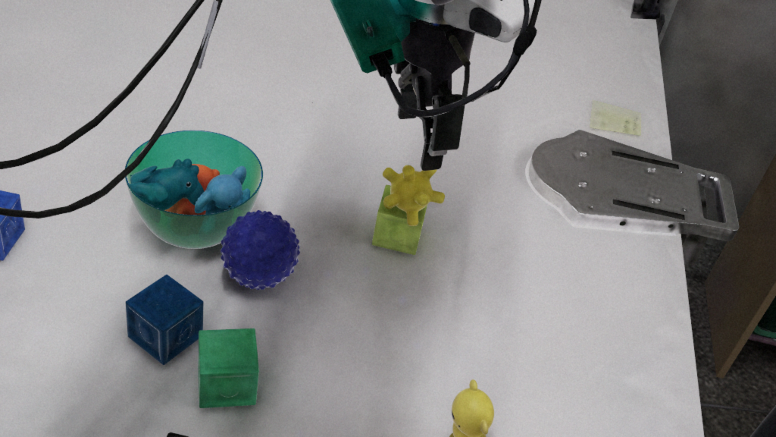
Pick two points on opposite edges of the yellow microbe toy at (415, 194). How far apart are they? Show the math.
Real span: about 6.8 cm
Edges: (387, 195), (444, 194)
Apparent span = sqrt((444 - 387)^2 + (195 - 194)^2) = 57 px
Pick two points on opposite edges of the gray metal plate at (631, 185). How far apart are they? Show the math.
Real span: about 28.3 cm
Edges: (529, 164), (737, 230)
Apparent span = sqrt((737 - 529)^2 + (230 - 164)^2) = 218 px
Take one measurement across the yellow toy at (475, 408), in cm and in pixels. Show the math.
Real span: about 3.9 cm
Edges: (451, 407), (494, 410)
Apparent span = sqrt((494 - 451)^2 + (410 - 407)^2) = 43 px
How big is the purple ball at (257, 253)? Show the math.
Real span: about 8.4 cm
Edges: (244, 286), (275, 214)
Apparent span = sqrt((275 - 244)^2 + (286 - 214)^2) = 78 px
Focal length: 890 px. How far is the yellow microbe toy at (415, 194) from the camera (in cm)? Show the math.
Depth = focal length * real span / apparent span = 890 * 6.8 / 57 = 106.2 cm
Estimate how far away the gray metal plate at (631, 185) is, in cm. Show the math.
Depth = focal length * real span / apparent span = 890 * 28.3 / 218 = 115.5 cm
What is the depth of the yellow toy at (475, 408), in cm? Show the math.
Depth = focal length * real span / apparent span = 890 * 3.9 / 43 = 80.7 cm
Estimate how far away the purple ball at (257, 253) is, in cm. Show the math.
Depth = focal length * real span / apparent span = 890 * 8.4 / 78 = 95.8 cm
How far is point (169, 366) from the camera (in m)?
0.89
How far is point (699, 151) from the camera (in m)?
2.01
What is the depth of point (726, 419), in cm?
177.1
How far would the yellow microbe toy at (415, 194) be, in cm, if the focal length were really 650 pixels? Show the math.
Depth = focal length * real span / apparent span = 650 * 6.8 / 57 = 77.5 cm
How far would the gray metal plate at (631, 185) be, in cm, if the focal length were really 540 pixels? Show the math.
Depth = focal length * real span / apparent span = 540 * 28.3 / 218 = 70.1 cm
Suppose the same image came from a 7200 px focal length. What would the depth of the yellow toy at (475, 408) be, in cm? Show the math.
Depth = focal length * real span / apparent span = 7200 * 3.9 / 43 = 653.0 cm
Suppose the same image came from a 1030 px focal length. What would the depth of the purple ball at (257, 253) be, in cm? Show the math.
Depth = focal length * real span / apparent span = 1030 * 8.4 / 78 = 110.9 cm
